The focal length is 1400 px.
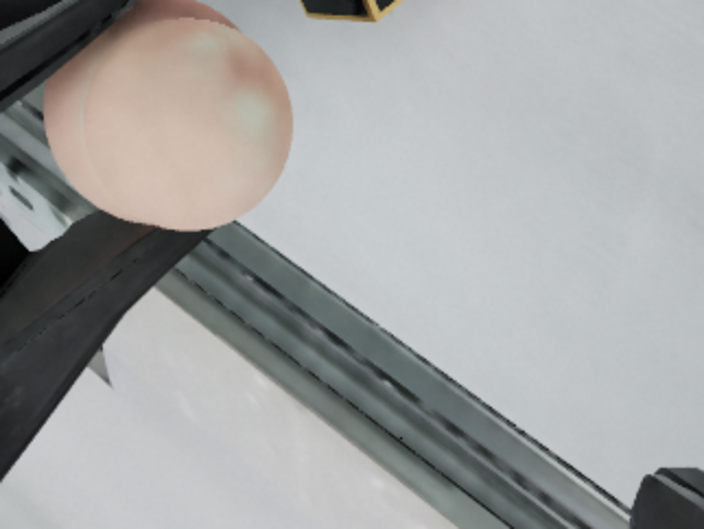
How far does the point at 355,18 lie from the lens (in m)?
0.287

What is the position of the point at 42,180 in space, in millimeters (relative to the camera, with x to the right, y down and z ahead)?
(-127, -35, 569)

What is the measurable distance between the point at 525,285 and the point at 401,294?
0.185 feet

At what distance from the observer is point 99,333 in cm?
25.3

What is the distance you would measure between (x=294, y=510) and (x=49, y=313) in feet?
1.110

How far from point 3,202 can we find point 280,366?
6.79 inches

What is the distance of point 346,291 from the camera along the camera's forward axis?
0.422m

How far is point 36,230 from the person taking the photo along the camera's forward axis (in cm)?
59.4

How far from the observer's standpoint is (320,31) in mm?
344

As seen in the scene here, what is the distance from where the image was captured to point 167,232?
0.819 feet

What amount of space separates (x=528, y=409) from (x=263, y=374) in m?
0.137

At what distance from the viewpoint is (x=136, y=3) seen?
23.6cm

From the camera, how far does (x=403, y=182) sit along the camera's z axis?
14.21 inches

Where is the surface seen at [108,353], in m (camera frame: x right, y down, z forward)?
(-0.109, 0.039, 0.616)
